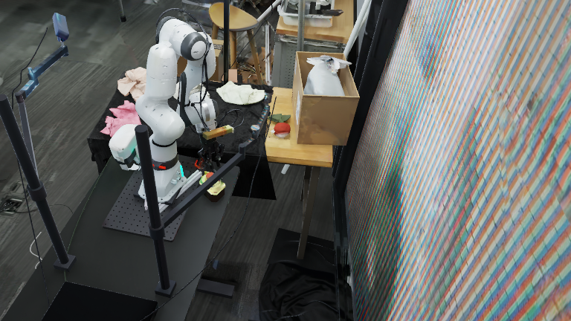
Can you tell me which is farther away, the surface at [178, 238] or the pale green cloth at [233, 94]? pale green cloth at [233, 94]
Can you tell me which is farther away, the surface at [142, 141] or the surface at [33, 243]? surface at [33, 243]
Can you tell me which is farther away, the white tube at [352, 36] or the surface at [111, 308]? white tube at [352, 36]
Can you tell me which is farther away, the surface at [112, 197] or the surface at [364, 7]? surface at [364, 7]
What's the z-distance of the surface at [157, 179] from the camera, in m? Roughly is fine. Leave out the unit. 2.0
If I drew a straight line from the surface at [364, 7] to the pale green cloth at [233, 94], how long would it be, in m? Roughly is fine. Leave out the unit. 0.9
